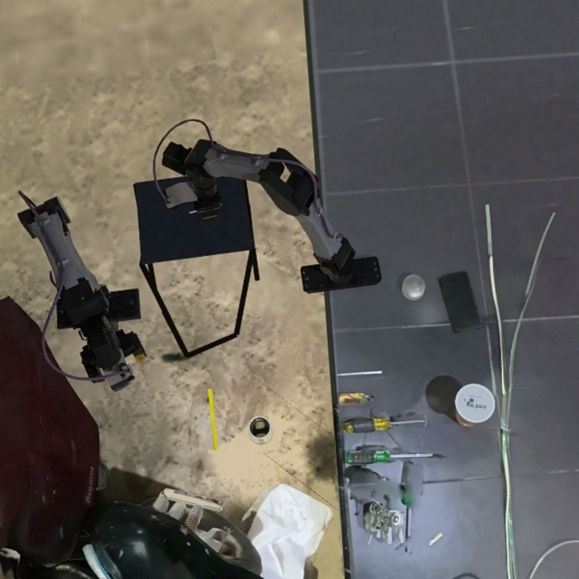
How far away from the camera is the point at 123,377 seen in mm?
1932

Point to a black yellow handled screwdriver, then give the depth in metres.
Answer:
[354, 425], 2.143 metres

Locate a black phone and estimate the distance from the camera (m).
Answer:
[459,314], 2.258 m

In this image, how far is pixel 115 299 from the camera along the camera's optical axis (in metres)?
2.283

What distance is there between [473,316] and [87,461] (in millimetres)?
992

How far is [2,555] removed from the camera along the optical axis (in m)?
1.770

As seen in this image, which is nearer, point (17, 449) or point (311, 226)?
point (17, 449)

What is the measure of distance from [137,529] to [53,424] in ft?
1.017

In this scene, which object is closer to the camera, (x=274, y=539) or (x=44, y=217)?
(x=44, y=217)

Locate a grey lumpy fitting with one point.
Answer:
[374,521]

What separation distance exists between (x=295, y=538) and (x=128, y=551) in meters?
0.531

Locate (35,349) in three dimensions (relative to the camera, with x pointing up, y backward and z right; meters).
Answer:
(-0.135, -2.033, -0.570)

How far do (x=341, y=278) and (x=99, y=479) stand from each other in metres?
0.746

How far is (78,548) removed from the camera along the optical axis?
76.23 inches

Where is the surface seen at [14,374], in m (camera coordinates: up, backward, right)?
(-0.178, -1.905, -0.578)

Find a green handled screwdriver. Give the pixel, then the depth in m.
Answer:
(359,457), 2.112 m

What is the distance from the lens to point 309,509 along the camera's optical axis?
2.228 metres

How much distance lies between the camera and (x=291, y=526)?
220.2 centimetres

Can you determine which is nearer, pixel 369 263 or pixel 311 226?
pixel 311 226

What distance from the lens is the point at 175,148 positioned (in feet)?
6.946

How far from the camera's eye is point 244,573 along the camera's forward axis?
1.871m
